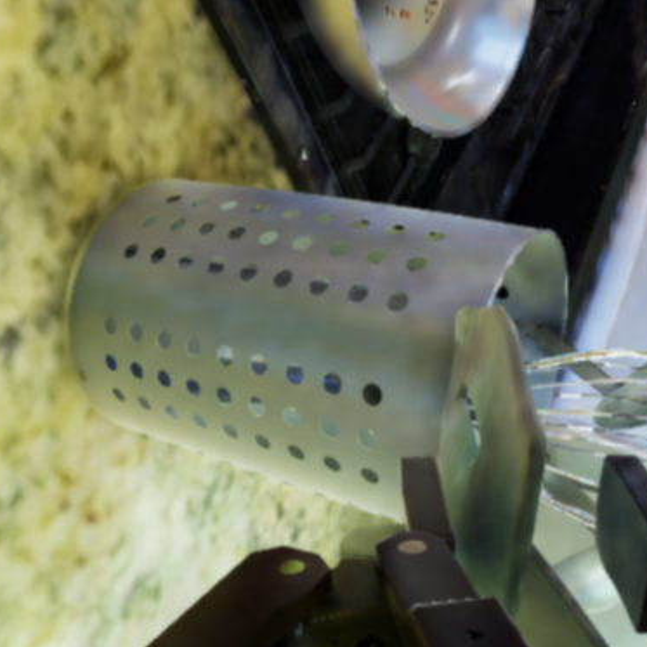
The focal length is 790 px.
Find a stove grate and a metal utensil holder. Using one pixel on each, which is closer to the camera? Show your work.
Stove grate: pixel (335, 146), depth ≈ 44.4 cm
Metal utensil holder: pixel (311, 437), depth ≈ 27.2 cm
Depths: 27.2 < 44.4
Closer: metal utensil holder
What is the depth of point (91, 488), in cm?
35.8
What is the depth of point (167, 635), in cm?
9.7
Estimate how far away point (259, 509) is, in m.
0.499
